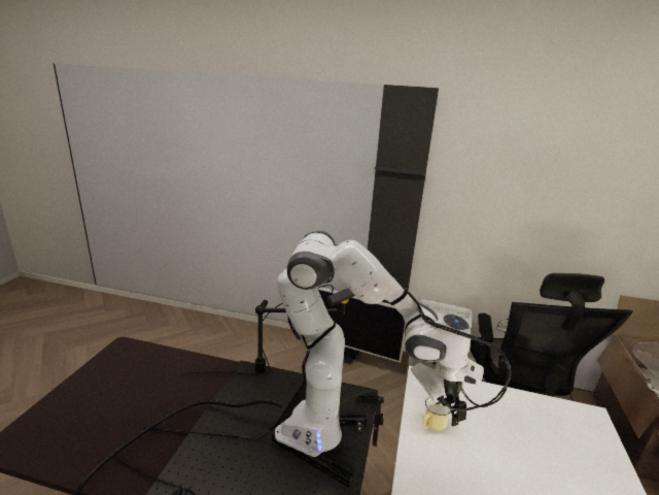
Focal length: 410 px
The depth of the black chair located at 566,332 is 2.0 meters.
The distance from the camera to the spot at pixel 187,442 is 1.4 meters.
Of the spot at pixel 420,483 and the spot at pixel 493,59, nearest the camera position is the spot at pixel 420,483.
